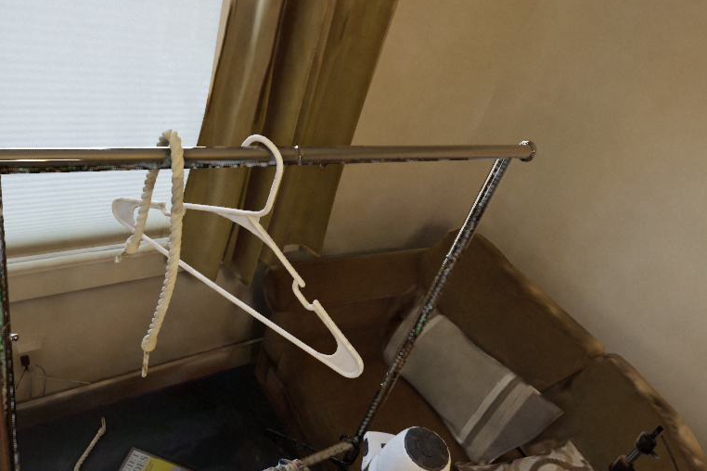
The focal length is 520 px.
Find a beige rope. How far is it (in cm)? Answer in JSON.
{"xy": [174, 245], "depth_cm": 53.6}
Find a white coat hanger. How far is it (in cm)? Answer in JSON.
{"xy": [346, 366], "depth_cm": 63.8}
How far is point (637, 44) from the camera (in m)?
1.82
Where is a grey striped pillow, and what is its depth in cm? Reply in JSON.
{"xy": [479, 418], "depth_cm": 173.2}
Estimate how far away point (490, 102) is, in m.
2.33
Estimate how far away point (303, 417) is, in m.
1.78
